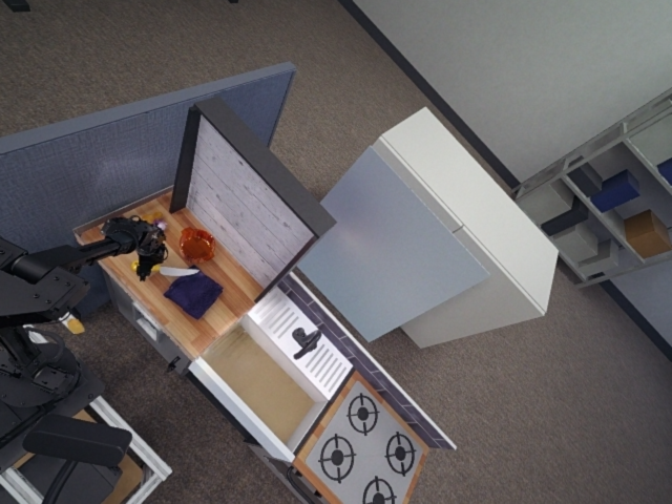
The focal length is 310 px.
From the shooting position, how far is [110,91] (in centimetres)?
149.4

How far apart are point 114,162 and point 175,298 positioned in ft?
1.089

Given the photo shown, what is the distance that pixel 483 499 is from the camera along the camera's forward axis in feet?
4.936

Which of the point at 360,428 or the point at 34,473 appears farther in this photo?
the point at 360,428

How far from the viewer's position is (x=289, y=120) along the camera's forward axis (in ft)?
6.599

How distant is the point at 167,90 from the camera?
1.654 m

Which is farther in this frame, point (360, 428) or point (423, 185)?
point (423, 185)

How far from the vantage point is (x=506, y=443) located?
1.719 meters

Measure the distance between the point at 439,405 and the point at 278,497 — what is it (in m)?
0.901

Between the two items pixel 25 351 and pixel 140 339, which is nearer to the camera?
pixel 25 351

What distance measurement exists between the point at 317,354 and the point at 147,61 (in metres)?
1.827

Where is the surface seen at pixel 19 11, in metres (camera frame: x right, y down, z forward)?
(-1.477, -1.124, 1.443)

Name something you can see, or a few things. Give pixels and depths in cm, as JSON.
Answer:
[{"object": "purple rag", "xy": [201, 287], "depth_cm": 78.4}, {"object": "orange-red container", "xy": [191, 239], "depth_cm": 82.9}]

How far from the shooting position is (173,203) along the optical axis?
2.625ft

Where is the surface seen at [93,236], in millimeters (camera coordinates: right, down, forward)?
(-567, -36, 725)

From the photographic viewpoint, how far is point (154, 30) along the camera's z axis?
70.60 inches

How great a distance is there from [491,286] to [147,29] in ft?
7.430

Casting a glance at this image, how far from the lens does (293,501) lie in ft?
3.724
